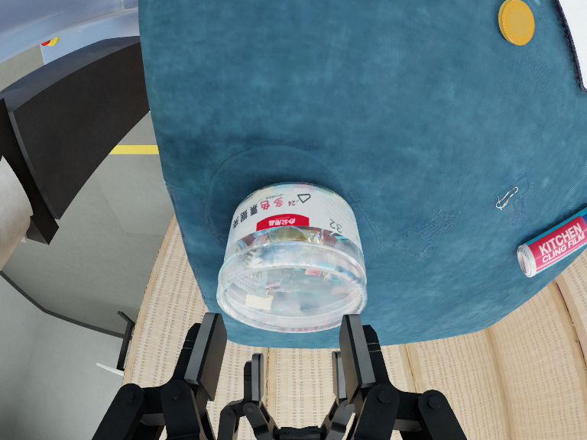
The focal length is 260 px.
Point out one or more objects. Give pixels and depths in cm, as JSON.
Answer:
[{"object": "orange disc", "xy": [510, 33], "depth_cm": 8.2}]

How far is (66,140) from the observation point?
0.200 metres

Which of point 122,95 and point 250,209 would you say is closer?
point 250,209

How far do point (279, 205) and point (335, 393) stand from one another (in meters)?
0.151

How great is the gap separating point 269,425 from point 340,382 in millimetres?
66

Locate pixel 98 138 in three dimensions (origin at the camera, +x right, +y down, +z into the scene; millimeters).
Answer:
(-264, -110, 264)

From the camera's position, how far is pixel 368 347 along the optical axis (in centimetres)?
9.5

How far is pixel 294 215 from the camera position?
15.2 cm

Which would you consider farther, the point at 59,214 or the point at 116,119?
the point at 116,119

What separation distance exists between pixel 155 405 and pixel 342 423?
5.79 inches

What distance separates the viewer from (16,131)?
0.124 m

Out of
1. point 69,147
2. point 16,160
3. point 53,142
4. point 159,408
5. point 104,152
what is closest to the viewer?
point 159,408

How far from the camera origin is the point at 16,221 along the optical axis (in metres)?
0.145

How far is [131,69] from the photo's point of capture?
0.969ft

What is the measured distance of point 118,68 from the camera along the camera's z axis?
0.260 metres

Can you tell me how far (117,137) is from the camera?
31.3 cm

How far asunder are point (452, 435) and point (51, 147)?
1.193ft

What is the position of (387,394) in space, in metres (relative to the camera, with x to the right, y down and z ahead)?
(0.032, 0.060, 0.070)
